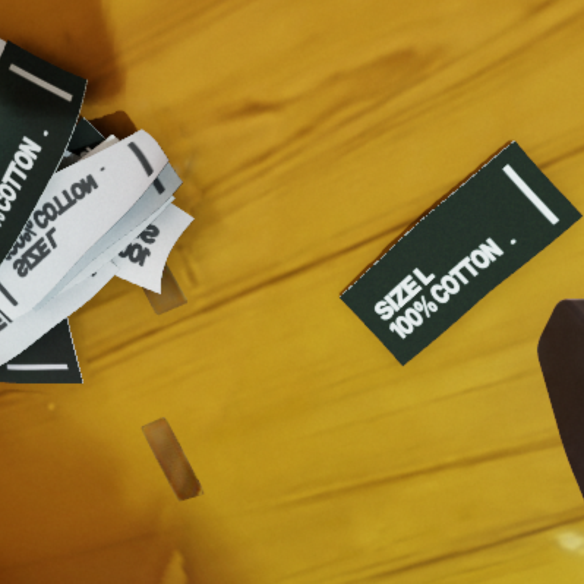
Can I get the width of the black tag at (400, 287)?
41 mm
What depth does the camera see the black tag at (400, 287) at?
255 mm
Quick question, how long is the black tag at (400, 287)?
90 mm
